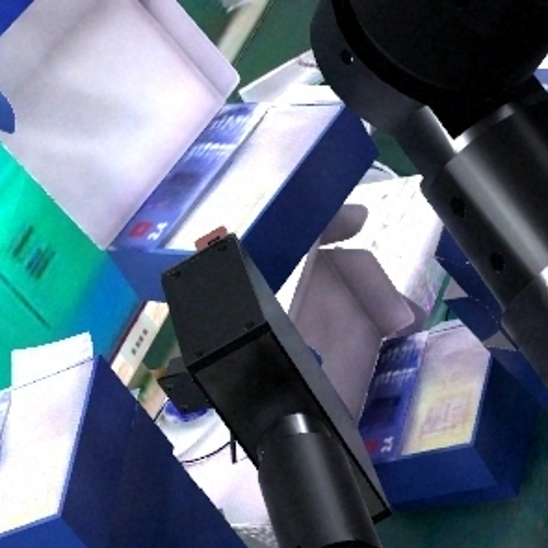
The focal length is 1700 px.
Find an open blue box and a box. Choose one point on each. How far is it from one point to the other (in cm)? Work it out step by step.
Open blue box: at (62, 101), depth ≈ 99.3 cm
Box: at (134, 508), depth ≈ 97.8 cm
Offset across the image ≈ 24.0 cm
Depth offset = 99.3 − 97.8 = 1.5 cm
Total distance = √(offset across the image² + depth offset²) = √(24.0² + 1.5²) = 24.0 cm
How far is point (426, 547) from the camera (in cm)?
124.3
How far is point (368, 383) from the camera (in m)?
1.28
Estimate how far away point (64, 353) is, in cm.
101.2
